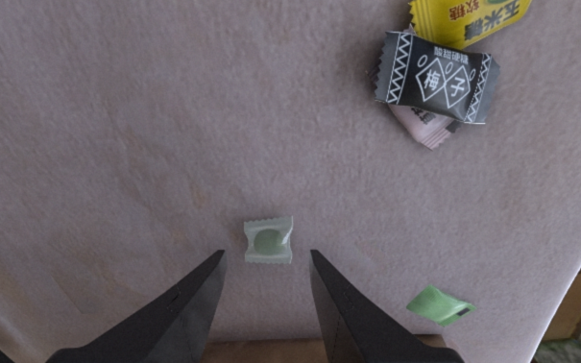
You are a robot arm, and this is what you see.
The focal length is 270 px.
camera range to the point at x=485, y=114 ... 11.9cm.
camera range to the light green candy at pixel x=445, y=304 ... 18.1cm.
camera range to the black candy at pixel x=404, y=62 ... 10.4cm.
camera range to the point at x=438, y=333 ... 20.3cm.
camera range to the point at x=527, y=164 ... 13.4cm.
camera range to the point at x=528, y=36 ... 11.0cm.
